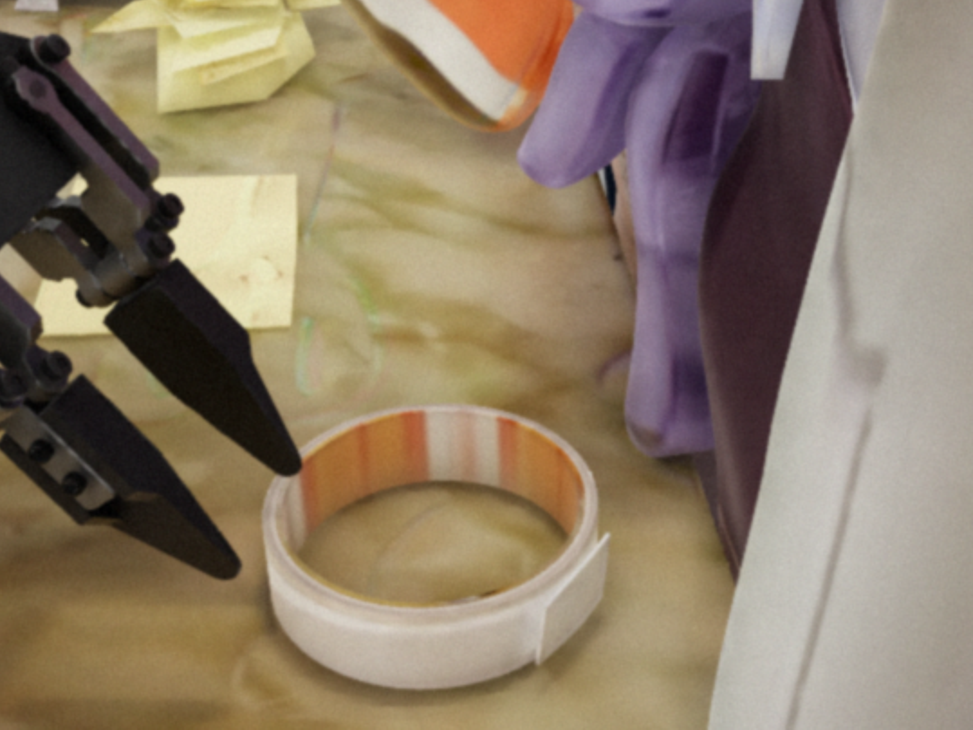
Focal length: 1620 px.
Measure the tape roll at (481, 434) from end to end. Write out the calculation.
Real size ≈ 8.3 cm
Endpoints: (267, 565), (597, 526)
Size in pixels = sqrt((597 - 267)^2 + (565 - 526)^2) = 332 px
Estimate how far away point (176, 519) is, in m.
0.365
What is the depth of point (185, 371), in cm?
39.8
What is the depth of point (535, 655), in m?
0.407
